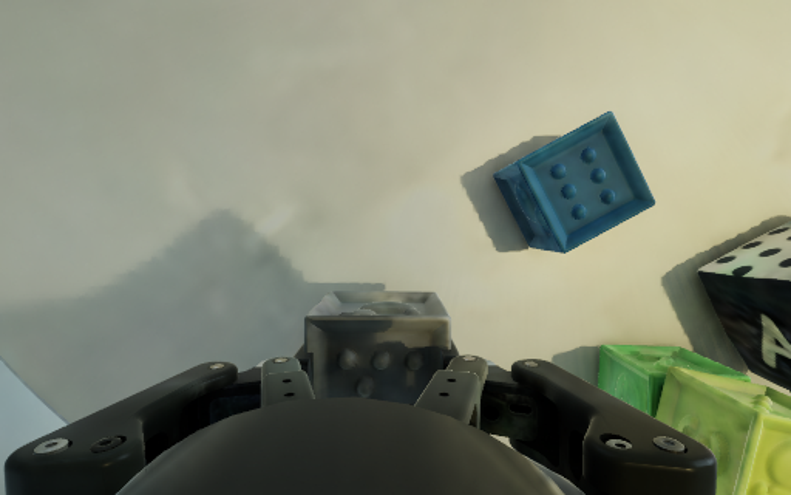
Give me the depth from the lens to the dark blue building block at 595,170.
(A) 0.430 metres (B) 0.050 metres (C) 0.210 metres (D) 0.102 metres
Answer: C
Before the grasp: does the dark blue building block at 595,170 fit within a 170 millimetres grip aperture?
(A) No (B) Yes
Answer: B
